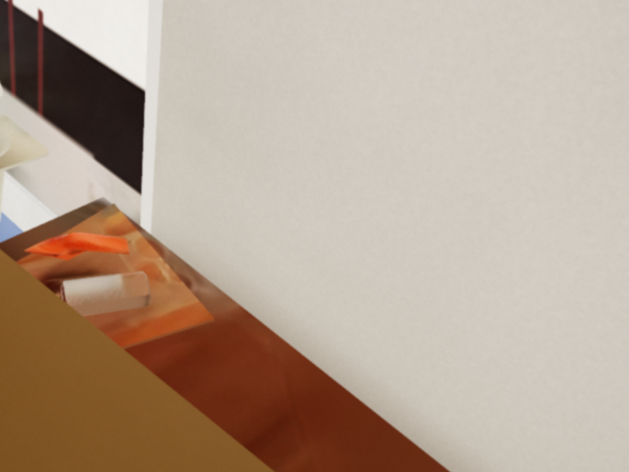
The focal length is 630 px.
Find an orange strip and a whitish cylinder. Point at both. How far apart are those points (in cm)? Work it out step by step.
Orange strip: pixel (77, 241), depth ≈ 46.6 cm
Whitish cylinder: pixel (124, 286), depth ≈ 42.8 cm
Difference across the image ≈ 5.3 cm
Depth difference = 46.6 − 42.8 = 3.8 cm
Distance = √(difference across the image² + depth difference²) = √(5.3² + 3.8²) = 6.5 cm
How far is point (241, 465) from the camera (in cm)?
26.5
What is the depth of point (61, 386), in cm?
26.3
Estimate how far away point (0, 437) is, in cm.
22.5
